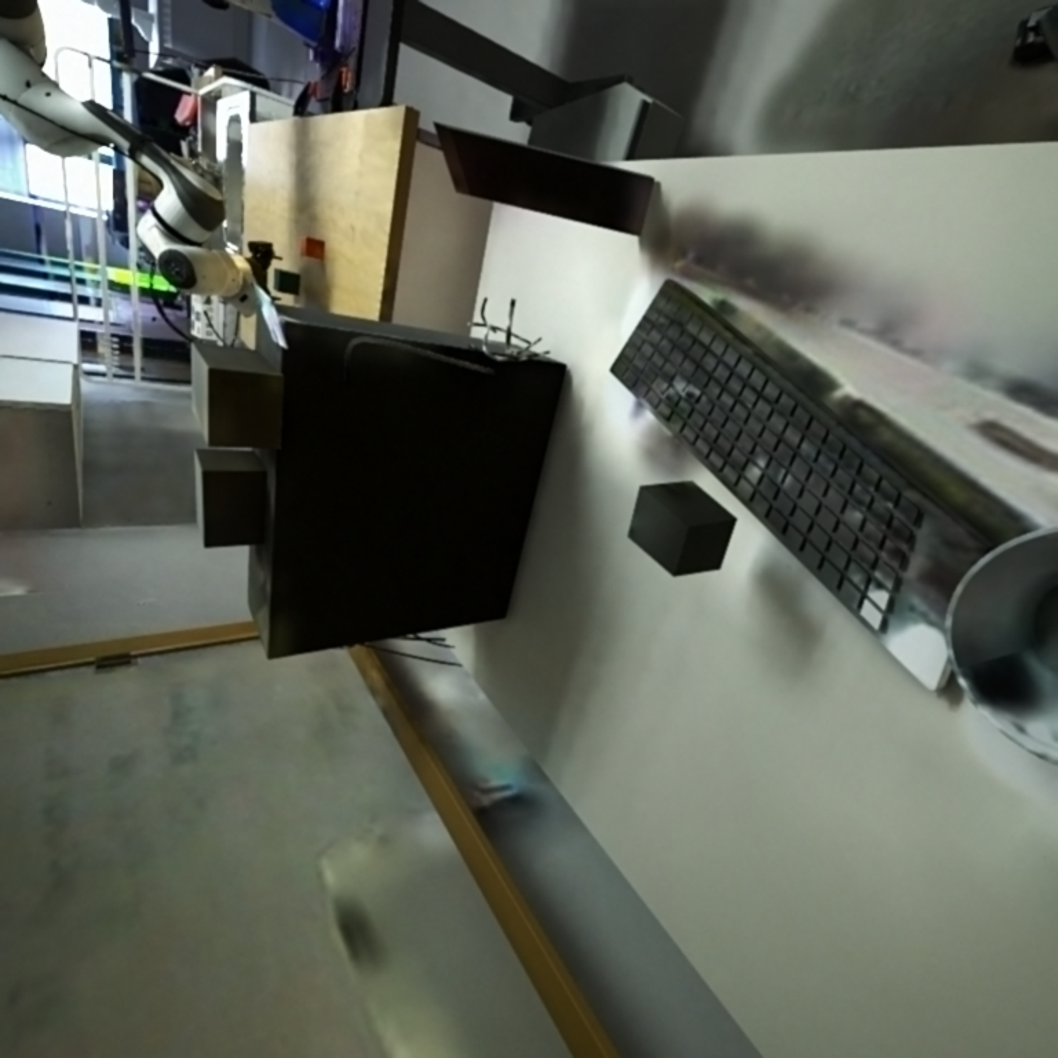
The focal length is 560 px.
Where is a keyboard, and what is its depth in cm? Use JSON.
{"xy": [754, 434], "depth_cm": 58.1}
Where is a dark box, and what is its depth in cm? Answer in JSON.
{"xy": [244, 390], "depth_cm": 60.9}
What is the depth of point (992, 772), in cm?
46.0
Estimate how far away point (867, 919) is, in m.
0.545
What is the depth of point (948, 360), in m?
0.469
